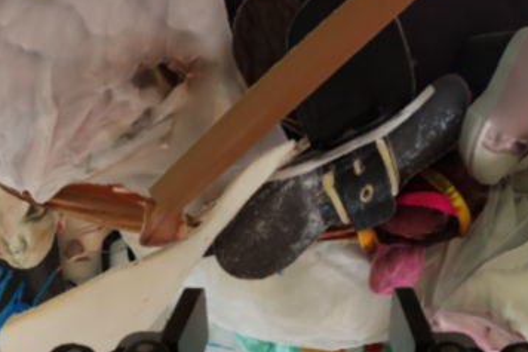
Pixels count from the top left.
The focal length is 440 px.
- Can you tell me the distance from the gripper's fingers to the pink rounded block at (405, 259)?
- 7.3 inches.
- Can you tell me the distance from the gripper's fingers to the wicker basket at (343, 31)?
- 3.9 inches.
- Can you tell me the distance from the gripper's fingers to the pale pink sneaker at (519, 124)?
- 9.1 inches.
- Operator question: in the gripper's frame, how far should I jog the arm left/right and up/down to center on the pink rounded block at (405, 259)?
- 3.0 inches right, then 2.0 inches down.
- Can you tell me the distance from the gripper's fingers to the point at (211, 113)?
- 6.3 inches.
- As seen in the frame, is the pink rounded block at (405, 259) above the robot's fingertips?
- Yes.
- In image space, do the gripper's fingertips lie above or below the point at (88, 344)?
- Above.
